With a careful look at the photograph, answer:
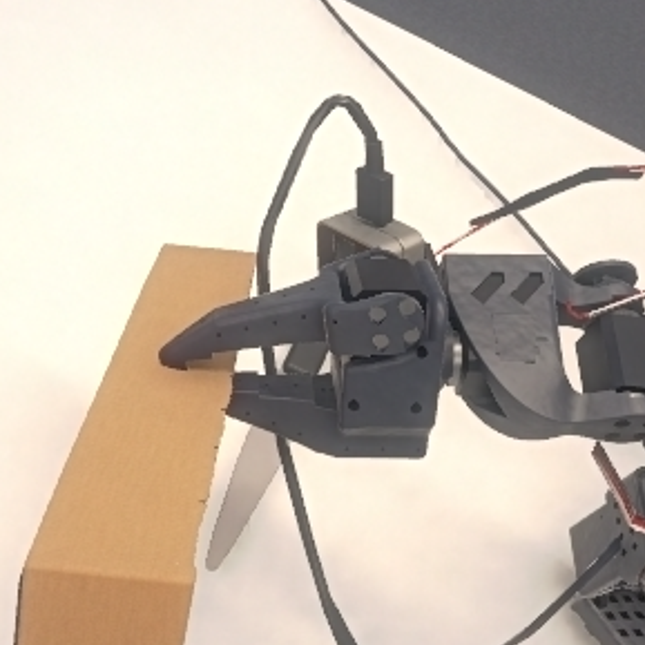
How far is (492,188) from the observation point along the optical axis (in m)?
0.741

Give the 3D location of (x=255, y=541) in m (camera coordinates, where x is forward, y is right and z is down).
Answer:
(0.575, -0.036, 0.119)

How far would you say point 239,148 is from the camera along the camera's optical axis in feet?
2.336

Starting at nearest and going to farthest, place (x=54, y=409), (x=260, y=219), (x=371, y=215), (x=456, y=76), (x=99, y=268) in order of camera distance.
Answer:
1. (x=371, y=215)
2. (x=54, y=409)
3. (x=99, y=268)
4. (x=260, y=219)
5. (x=456, y=76)

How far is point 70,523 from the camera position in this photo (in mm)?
278

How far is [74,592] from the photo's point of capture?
10.31 inches

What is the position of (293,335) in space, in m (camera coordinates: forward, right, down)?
(0.365, -0.010, 0.005)

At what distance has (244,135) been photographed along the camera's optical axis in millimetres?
719

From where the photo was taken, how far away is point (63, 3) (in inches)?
29.01

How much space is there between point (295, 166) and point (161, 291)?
0.077 meters

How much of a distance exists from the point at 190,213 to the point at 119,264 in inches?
2.44

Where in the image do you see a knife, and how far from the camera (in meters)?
(262, 465), 0.597 meters

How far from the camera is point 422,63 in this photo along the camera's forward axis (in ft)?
2.613

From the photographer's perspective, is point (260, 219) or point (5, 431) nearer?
point (5, 431)

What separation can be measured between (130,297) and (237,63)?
8.28 inches

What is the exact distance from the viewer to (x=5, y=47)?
2.309 feet

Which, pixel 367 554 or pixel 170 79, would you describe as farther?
pixel 170 79

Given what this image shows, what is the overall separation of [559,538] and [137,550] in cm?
40.8
